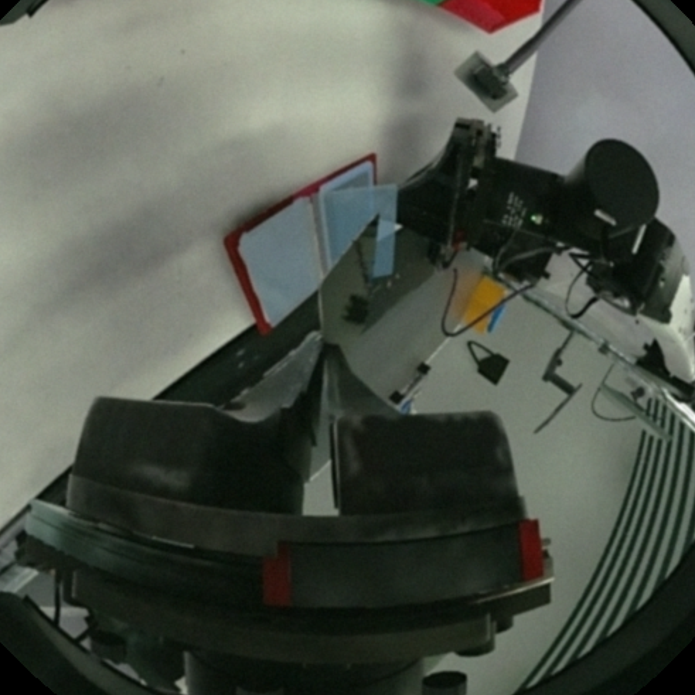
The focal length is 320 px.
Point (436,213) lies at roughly 24.5 cm from the camera.
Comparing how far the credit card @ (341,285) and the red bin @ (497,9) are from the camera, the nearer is the credit card.
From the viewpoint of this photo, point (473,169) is 22.1 cm away.
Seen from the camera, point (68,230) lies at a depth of 10.7 cm.
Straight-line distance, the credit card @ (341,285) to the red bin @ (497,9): 33.7 cm.
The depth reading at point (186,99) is 11.2 cm.
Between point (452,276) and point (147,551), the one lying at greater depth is point (452,276).
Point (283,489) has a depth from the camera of 7.8 cm.
